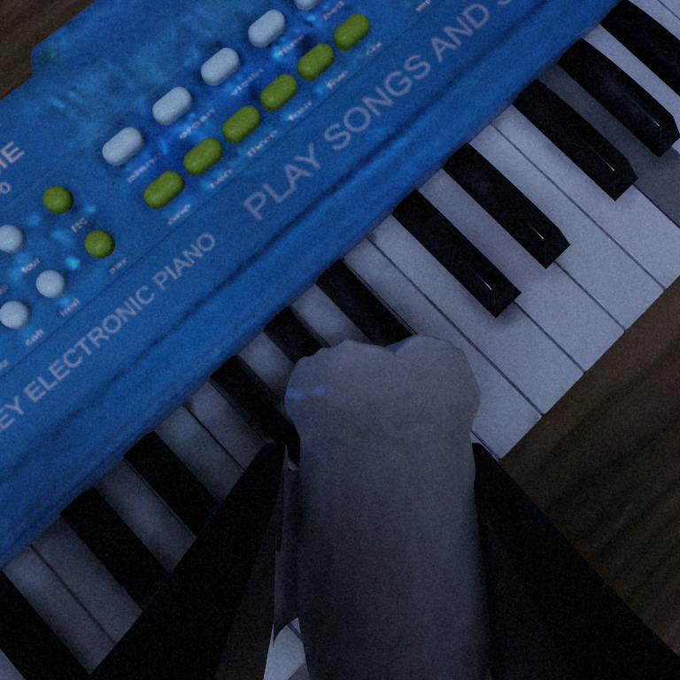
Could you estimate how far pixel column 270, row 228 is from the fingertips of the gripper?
2.6 inches
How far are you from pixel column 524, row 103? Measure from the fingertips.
4.5 inches
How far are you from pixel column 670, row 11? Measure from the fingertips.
6.5 inches
